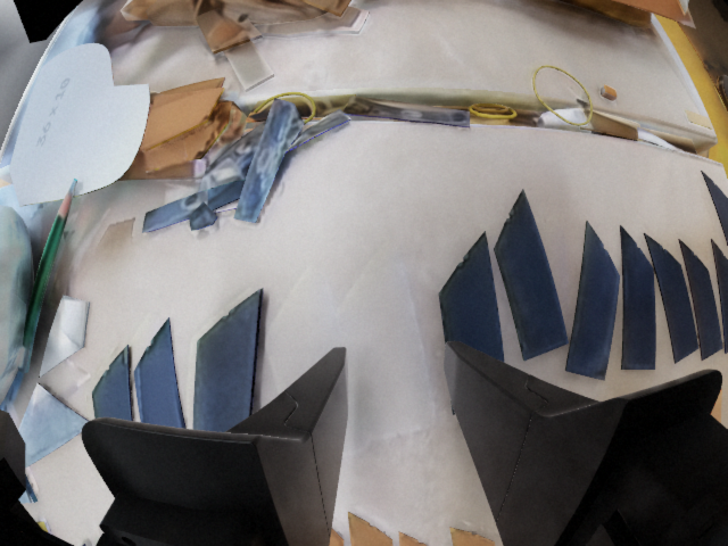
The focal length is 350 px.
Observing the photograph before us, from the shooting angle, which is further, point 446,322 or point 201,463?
point 446,322

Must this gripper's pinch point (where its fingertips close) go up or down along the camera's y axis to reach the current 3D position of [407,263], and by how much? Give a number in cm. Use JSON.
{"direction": "up", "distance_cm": 3.2}

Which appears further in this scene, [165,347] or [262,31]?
[262,31]

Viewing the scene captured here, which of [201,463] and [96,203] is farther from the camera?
[96,203]

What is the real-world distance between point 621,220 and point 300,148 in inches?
6.06

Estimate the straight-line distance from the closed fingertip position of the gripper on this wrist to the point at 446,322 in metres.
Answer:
0.029

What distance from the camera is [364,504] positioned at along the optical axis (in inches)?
4.57

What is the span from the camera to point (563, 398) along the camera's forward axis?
0.060m

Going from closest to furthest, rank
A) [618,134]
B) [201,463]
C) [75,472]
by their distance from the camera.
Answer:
1. [201,463]
2. [75,472]
3. [618,134]

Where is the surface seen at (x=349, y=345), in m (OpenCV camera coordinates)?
(-0.005, 0.027, 0.128)

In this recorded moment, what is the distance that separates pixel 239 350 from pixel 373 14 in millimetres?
184

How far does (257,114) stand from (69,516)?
23.4 centimetres

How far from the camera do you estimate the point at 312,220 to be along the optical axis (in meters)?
0.136

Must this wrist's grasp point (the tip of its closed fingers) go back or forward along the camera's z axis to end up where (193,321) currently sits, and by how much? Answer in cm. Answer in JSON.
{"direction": "forward", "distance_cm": 2.0}

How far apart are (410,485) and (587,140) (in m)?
0.179

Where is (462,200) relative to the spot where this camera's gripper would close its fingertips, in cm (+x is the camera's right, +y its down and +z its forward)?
(3.0, -5.7, 2.8)

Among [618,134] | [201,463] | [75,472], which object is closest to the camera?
[201,463]

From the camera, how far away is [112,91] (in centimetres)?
11.5

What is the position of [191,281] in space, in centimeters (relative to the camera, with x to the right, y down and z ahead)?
(-7.0, 0.3, 13.2)

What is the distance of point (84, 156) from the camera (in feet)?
0.377

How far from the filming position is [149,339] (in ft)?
0.419

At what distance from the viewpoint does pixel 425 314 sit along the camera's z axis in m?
0.130

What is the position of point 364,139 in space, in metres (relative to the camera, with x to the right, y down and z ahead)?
(0.000, -0.057, 0.143)

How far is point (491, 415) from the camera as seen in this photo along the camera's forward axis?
0.073 m

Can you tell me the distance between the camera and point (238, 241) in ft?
0.443

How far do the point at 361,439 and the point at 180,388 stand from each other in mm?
75

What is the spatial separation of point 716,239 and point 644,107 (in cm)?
9.2
